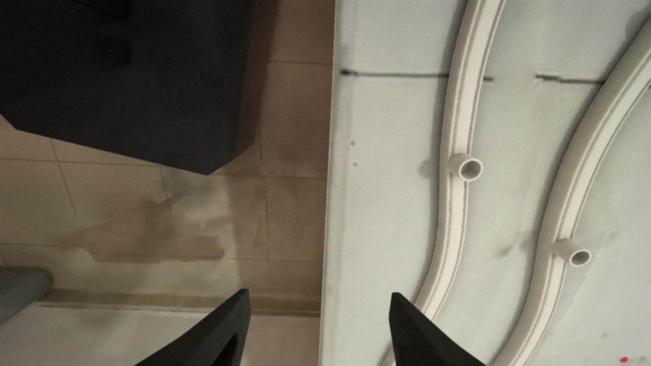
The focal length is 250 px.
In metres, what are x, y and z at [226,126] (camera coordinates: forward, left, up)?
(0.637, 0.251, 0.144)

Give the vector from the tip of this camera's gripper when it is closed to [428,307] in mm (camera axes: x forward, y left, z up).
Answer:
(100, -84, -51)

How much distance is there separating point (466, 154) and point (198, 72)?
0.631 meters

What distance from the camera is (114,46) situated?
0.537 m

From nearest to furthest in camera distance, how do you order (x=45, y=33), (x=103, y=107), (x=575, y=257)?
(x=575, y=257)
(x=45, y=33)
(x=103, y=107)

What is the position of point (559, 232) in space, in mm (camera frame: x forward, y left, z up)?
(178, -164, -35)

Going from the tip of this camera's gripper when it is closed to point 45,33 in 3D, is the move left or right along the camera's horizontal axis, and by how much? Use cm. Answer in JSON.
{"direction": "left", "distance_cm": 44.6}

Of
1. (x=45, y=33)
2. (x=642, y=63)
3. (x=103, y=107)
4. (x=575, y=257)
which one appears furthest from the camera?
(x=103, y=107)

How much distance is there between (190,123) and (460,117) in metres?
0.651

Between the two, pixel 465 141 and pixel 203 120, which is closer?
pixel 465 141

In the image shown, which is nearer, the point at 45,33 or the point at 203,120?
the point at 45,33

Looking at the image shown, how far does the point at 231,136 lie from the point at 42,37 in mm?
341

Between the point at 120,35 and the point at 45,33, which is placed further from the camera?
the point at 120,35

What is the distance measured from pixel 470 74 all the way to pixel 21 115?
3.197ft

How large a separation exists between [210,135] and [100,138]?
28.6 cm

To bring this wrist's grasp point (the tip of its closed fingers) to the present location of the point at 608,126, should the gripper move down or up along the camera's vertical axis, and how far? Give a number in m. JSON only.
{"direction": "up", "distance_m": 0.082}

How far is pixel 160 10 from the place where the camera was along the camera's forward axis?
21.63 inches

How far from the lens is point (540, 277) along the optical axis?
0.646 feet

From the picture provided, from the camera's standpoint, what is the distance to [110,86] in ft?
1.981

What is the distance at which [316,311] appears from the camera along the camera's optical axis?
108.5 centimetres

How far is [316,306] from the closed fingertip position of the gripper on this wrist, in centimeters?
112.1

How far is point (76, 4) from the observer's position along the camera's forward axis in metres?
0.545

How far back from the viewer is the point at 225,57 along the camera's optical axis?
1.908 ft

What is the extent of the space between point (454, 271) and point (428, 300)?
32mm

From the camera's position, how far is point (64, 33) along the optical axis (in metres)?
0.432

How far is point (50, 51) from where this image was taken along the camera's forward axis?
0.418m

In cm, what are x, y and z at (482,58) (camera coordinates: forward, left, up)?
(13.9, -8.7, 6.9)
